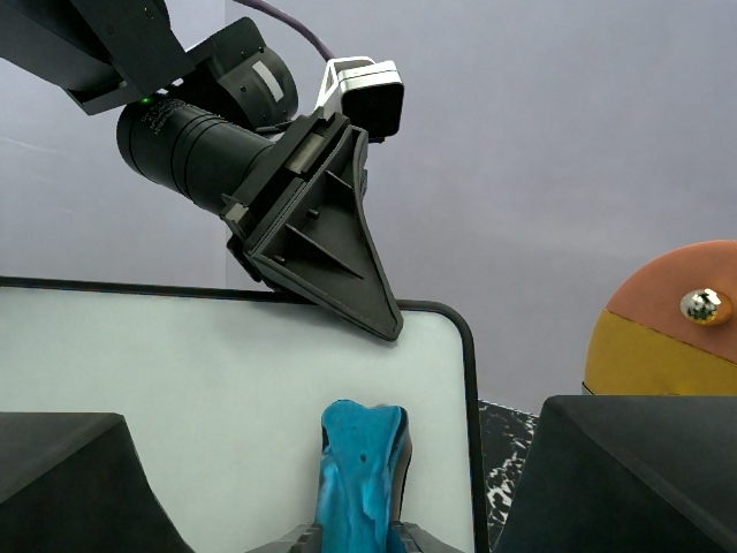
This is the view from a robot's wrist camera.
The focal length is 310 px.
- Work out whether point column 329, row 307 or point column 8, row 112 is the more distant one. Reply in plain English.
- Point column 8, row 112 sits farther back.
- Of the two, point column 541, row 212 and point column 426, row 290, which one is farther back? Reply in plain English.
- Point column 426, row 290, it's more distant.
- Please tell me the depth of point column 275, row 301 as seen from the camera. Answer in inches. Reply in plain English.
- It's 6.4in away.
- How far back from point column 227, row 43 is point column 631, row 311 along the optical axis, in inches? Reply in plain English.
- Depth difference is 2.7in.
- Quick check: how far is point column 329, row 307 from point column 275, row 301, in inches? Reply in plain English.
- 1.2in
